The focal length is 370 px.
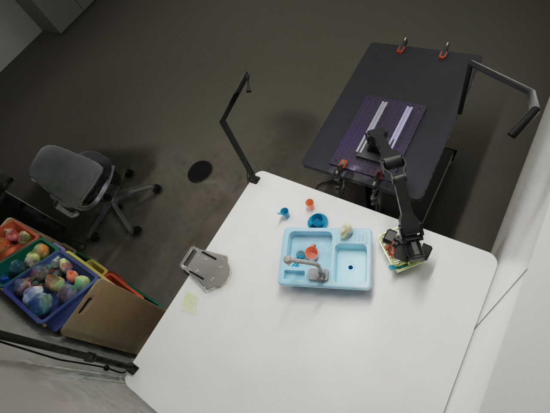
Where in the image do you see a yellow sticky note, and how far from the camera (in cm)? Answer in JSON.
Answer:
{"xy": [187, 304], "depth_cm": 173.4}

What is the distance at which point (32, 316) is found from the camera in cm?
164.9

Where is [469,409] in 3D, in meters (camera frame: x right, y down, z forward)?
(0.452, 0.470, 0.851)

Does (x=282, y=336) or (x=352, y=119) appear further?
(x=352, y=119)

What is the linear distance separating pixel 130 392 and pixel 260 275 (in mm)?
745

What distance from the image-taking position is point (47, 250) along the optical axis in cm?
200.8

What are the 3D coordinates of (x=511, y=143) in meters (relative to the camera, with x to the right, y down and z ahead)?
(1.550, -0.409, 2.399)

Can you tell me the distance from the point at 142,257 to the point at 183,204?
503mm

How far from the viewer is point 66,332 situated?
1.722 metres

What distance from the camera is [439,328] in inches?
55.41

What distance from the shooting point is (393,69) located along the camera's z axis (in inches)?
76.93

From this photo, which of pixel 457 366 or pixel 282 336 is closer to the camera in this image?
pixel 457 366

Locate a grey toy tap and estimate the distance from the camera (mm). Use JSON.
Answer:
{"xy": [322, 276], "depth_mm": 1477}

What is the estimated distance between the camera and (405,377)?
1360 mm

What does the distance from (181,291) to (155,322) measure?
2.064 ft

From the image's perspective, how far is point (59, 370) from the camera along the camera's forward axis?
1357 millimetres

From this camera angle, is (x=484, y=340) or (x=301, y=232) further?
(x=301, y=232)

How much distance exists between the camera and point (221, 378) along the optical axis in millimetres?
1534

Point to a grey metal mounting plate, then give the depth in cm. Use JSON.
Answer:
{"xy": [206, 269], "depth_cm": 178.0}

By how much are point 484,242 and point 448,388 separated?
1.126m
